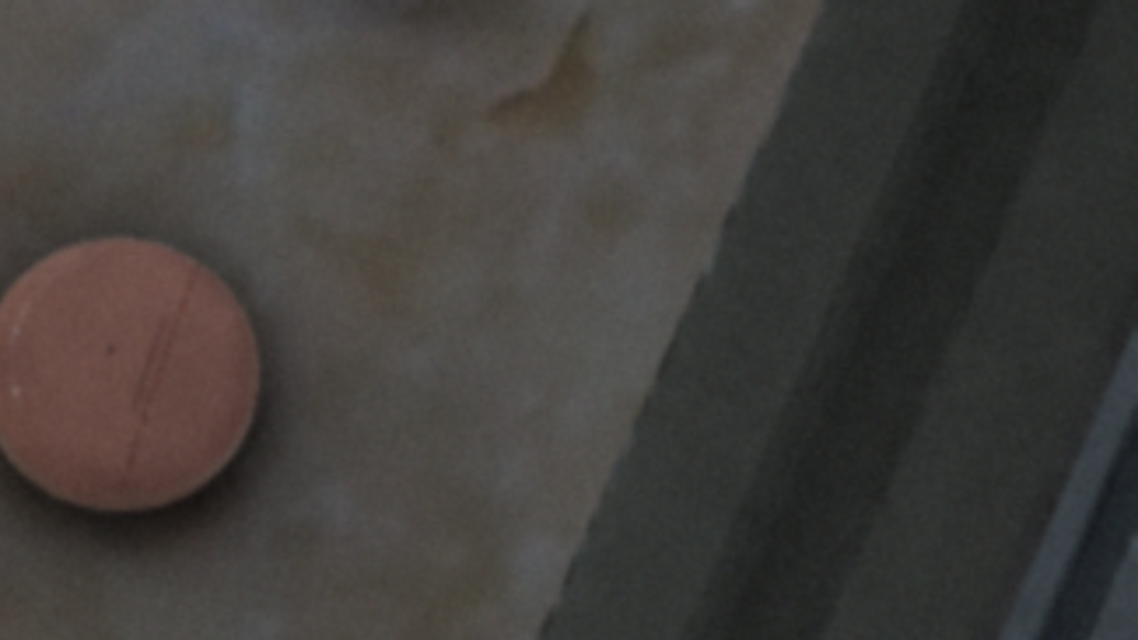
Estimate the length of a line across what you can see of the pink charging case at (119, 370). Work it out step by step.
Real size ≈ 5.1 cm
Opposite edges: (119, 237), (119, 509)
Apparent size = 509 − 237 = 272 px
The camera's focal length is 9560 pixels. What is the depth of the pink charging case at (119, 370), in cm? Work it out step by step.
Depth = focal length × real size ÷ apparent size = 9560 × 5.1 ÷ 272 = 179.2 cm
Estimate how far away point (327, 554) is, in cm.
176.4
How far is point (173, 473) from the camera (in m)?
1.75
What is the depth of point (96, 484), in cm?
175.0
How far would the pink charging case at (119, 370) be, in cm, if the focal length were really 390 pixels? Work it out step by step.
Depth = focal length × real size ÷ apparent size = 390 × 5.1 ÷ 272 = 7.3 cm
